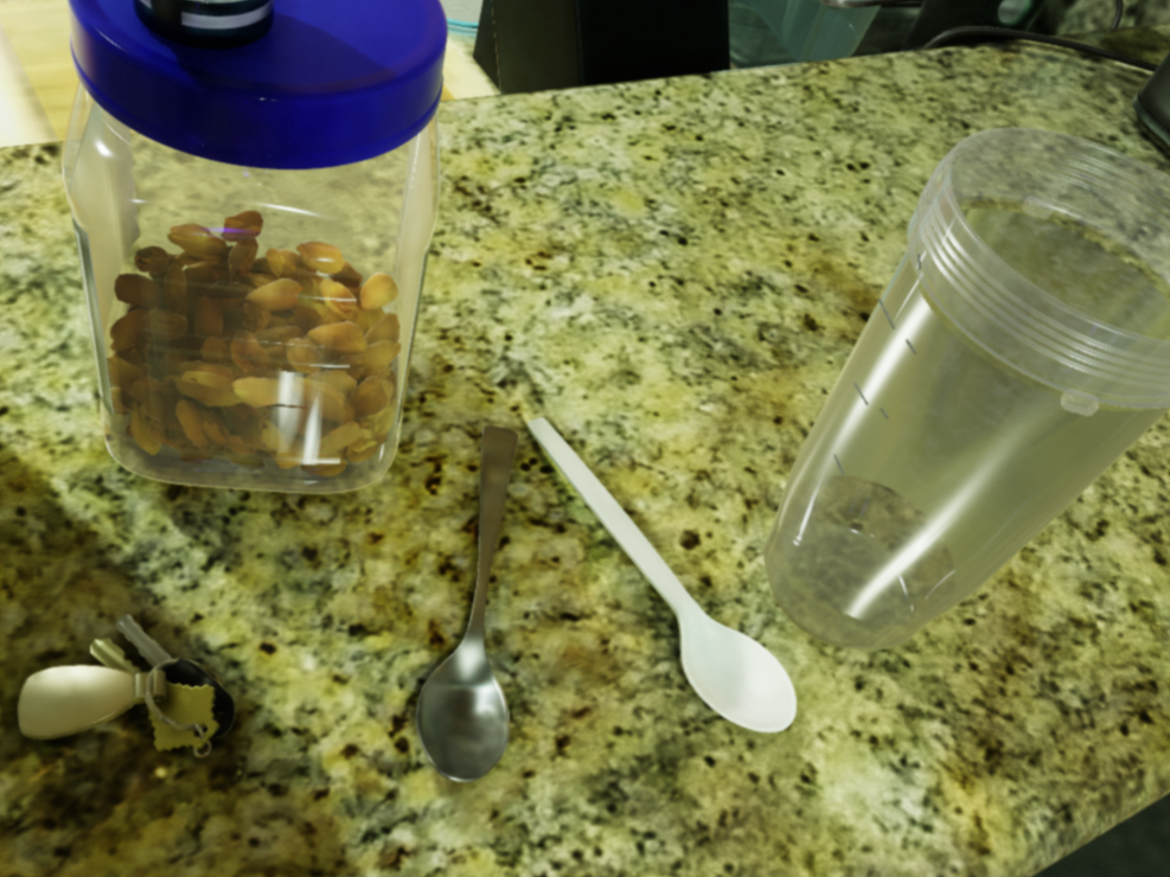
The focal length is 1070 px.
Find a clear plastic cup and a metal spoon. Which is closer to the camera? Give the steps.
Clear plastic cup: pixel (1040, 363), depth ≈ 29.3 cm
Metal spoon: pixel (468, 687), depth ≈ 38.8 cm
Compare the depths: 29.3 < 38.8
Closer to the camera: clear plastic cup
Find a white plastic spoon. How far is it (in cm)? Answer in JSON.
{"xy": [733, 692], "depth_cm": 40.9}
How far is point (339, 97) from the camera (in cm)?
30.2
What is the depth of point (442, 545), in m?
0.43
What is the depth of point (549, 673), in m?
0.40
